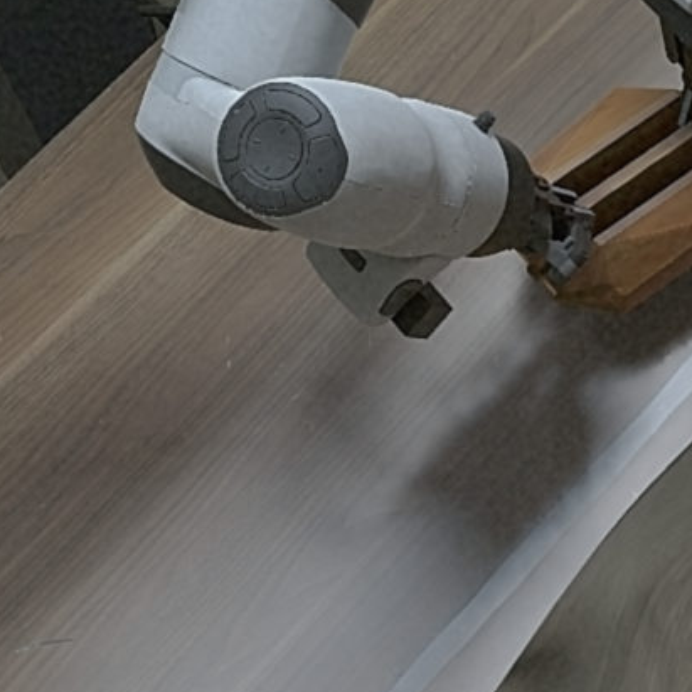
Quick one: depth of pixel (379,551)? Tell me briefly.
Pixel (379,551) is at a depth of 4.9 feet.
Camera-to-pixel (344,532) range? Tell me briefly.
In this image, the depth of pixel (344,532) is roughly 4.9 feet.
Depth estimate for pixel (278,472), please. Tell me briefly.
The distance between the lens and pixel (278,472) is 5.0 feet.
